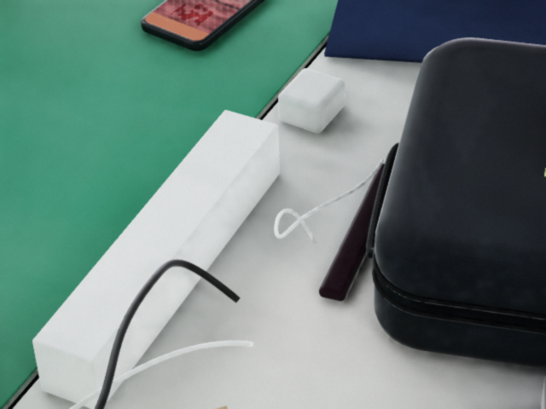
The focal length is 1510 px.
### If I drew a straight line from the spot at 347,298 to the charger located at 308,103, how long would it be? No need to be exact. Reply in plain English.
~19 cm

### From the camera's point of view, which is nearer: the spot at 306,184 or the spot at 411,264? Reply in plain English.
The spot at 411,264, I think.

### How far does the charger located at 308,103 lie from the point of view of this shot? No need to be exact. Reply in plain English.
Estimated at 119 cm.

### Length of the straight line joining the spot at 411,264 and the spot at 178,159? No need to be exact. Reply in plain English.
approx 28 cm

